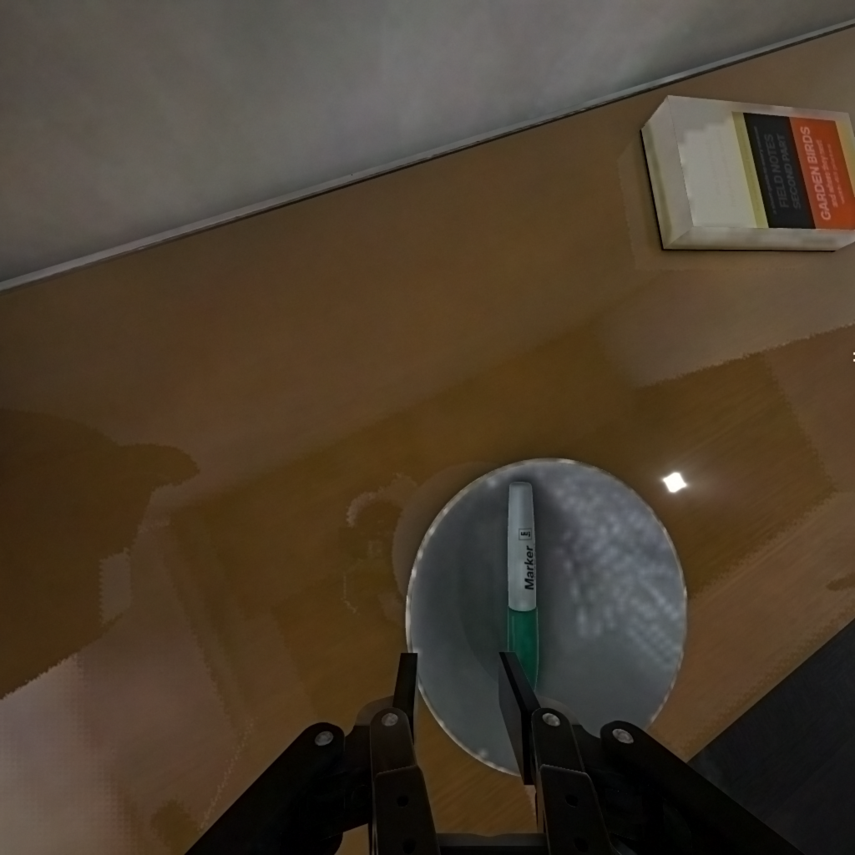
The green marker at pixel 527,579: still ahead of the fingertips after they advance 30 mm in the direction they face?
Yes
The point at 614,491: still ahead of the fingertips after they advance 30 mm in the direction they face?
Yes
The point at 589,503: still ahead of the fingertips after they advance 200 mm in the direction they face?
No
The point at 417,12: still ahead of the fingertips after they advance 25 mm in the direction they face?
No
